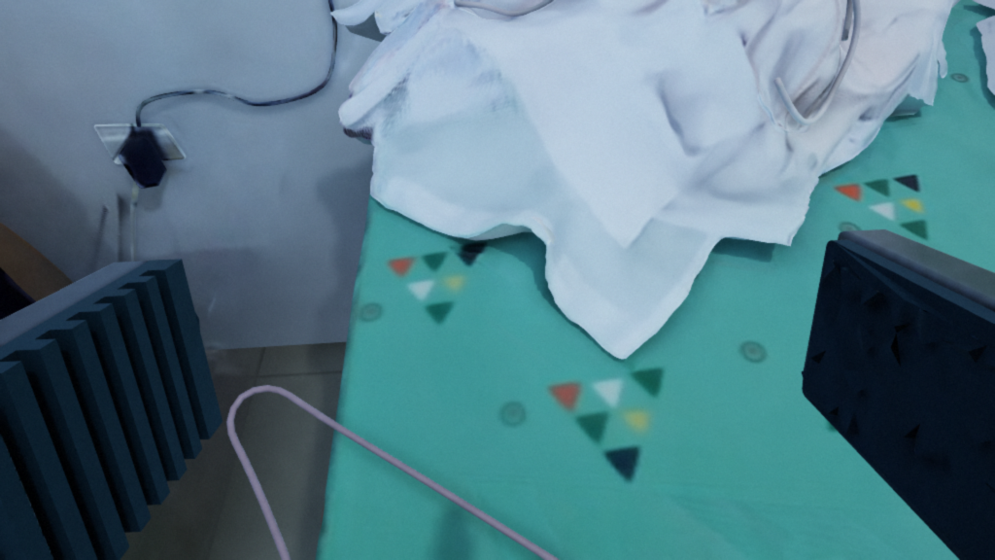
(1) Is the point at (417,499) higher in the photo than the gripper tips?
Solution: No.
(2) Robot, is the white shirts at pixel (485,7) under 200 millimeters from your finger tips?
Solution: No.
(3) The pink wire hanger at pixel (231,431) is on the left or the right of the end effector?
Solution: left
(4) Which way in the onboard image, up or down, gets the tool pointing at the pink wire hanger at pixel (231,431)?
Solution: down
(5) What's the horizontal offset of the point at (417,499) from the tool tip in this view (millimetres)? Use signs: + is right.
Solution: -37
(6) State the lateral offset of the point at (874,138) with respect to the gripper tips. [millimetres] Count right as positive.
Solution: 275
